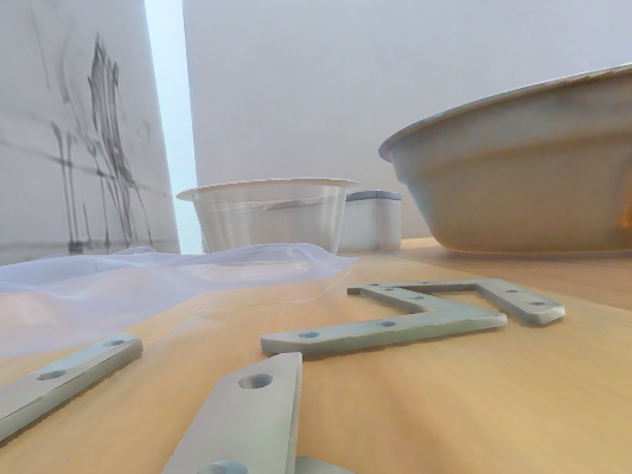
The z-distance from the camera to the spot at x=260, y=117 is 51 centimeters.
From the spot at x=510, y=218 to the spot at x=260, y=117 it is 41 centimeters.
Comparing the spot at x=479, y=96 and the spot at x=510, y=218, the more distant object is the spot at x=479, y=96.
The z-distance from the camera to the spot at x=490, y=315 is 7 centimeters.
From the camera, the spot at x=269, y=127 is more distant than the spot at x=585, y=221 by 35 centimeters.
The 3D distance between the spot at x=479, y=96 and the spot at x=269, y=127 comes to 30 centimeters.
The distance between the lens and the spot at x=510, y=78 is 53 centimeters.
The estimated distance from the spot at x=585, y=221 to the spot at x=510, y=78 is 46 centimeters.
